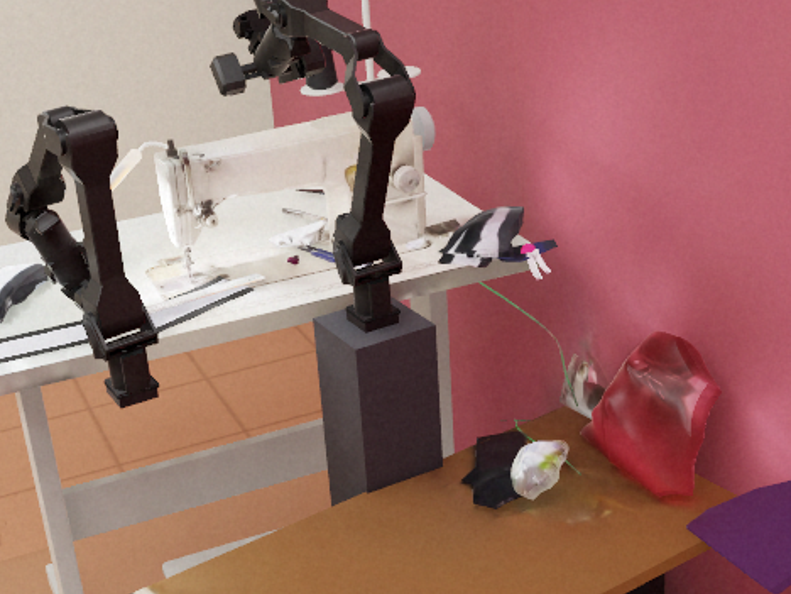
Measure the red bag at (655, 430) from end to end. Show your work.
Real size: about 20.2 cm
Opposite edges: (628, 473), (703, 360)
Size in pixels = sqrt((703 - 628)^2 + (473 - 360)^2) = 136 px
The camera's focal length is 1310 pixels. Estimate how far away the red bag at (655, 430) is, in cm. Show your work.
Distance = focal length * real size / size in pixels = 1310 * 20.2 / 136 = 194.6 cm
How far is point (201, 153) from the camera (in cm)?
216.1
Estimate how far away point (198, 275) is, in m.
2.268
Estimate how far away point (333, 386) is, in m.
2.066
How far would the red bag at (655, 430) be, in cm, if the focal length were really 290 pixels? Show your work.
Distance = focal length * real size / size in pixels = 290 * 20.2 / 136 = 43.1 cm
